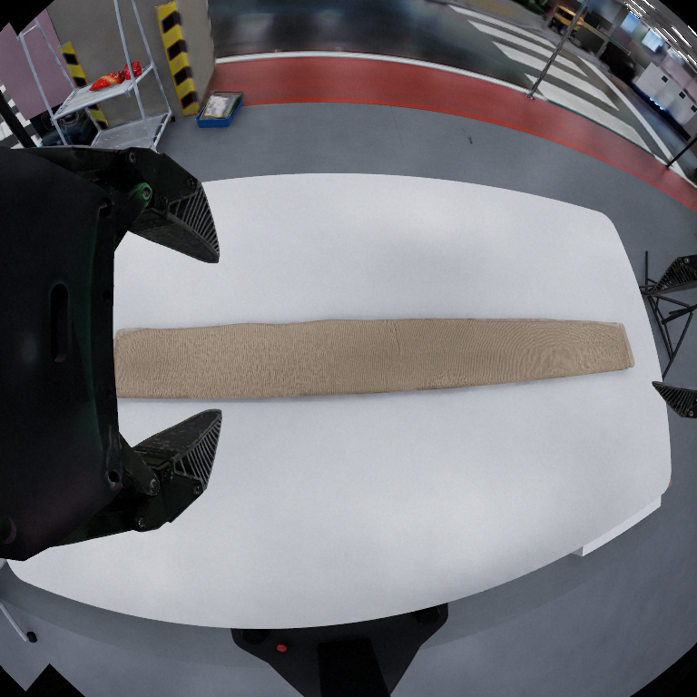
**Question:** Estimate how far from the lens the blue bin at x=223, y=104 is. Measure in m. Roughly is fine. Just the number.
**Answer:** 1.40

**Question:** Find the depth of the long brown towel strip at x=400, y=362. Measure in m. Roughly is fine. Just the number.
**Answer:** 0.36

**Question:** the depth at the rack at x=81, y=102 (m)? Roughly is fine. Just the number.
**Answer:** 0.91

**Question:** From the camera's point of view, which is nearer: the surface at x=422, y=153 or the surface at x=509, y=446?
**Answer:** surface at x=509, y=446

**Question:** Depth to the surface at x=292, y=439, please. Measure in m. Roughly is fine. Just the number.
**Answer:** 0.34

